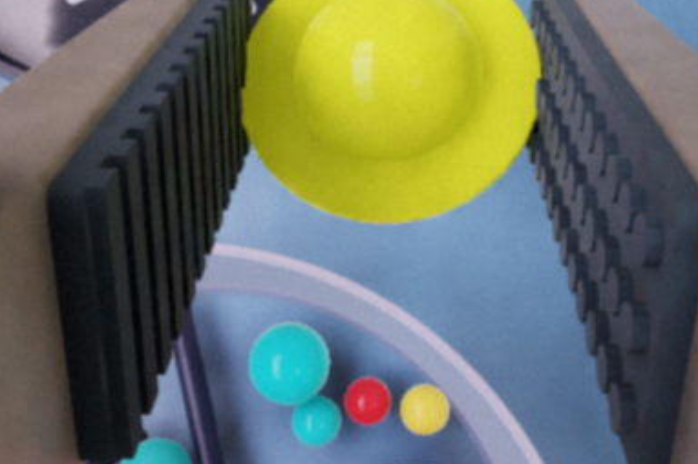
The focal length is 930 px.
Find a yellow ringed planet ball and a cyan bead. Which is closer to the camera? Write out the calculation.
Yellow ringed planet ball: pixel (428, 116), depth: about 8.9 cm
Cyan bead: pixel (285, 368), depth: about 15.8 cm
Comparison: 8.9 < 15.8
Closer to the camera: yellow ringed planet ball
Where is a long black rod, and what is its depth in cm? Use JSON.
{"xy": [189, 384], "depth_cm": 16.6}
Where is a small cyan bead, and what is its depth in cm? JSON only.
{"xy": [322, 417], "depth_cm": 16.3}
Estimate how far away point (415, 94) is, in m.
0.088
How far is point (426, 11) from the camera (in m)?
0.090
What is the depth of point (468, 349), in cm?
17.6
